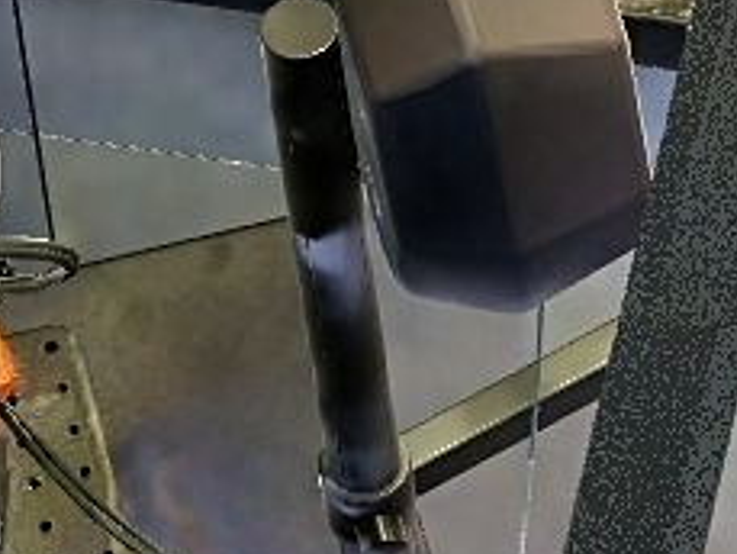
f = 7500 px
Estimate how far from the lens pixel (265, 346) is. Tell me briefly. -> 3.70 m.
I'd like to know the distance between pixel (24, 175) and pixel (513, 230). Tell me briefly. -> I'd say 1.09 m.
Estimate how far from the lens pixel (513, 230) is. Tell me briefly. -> Roughly 2.92 m from the viewpoint.
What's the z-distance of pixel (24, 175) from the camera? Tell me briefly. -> 3.98 m, roughly.
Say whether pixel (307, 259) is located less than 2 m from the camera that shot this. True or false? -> false
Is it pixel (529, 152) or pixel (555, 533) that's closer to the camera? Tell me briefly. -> The closer one is pixel (529, 152).
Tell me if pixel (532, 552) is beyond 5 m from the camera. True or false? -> false
